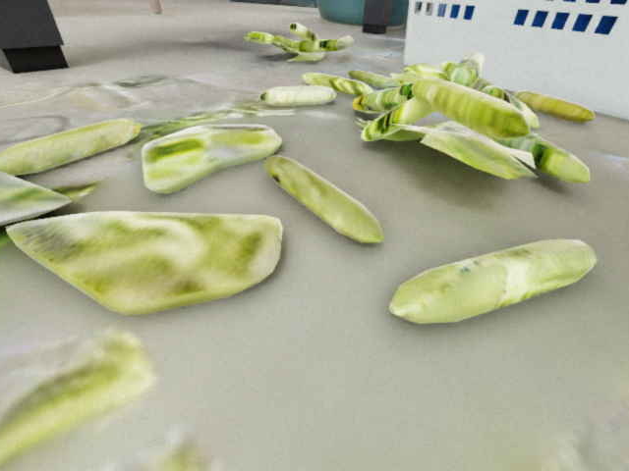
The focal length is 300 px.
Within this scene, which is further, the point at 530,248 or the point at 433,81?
the point at 433,81

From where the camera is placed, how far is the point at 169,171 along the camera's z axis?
0.366ft

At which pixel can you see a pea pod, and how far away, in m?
(337, 202), 0.094 m

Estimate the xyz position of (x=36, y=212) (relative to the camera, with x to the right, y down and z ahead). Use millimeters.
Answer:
(-84, -7, 87)

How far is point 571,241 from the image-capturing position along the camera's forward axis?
0.09 meters

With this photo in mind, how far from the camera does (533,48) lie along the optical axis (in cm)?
25.3

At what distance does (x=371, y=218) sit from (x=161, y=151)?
0.305 ft

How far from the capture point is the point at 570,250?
82mm

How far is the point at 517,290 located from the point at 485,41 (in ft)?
0.99

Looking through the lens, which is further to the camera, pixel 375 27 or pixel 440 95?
pixel 375 27

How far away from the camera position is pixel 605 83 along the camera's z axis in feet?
0.75

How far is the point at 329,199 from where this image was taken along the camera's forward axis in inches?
3.76

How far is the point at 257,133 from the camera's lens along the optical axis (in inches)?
5.73

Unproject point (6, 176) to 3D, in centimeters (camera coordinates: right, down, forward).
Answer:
(-10.7, -2.1, 10.0)

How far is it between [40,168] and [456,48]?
35.0 cm

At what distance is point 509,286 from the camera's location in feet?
0.24

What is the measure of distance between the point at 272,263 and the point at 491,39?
0.32 meters

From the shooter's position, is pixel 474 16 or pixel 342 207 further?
pixel 474 16
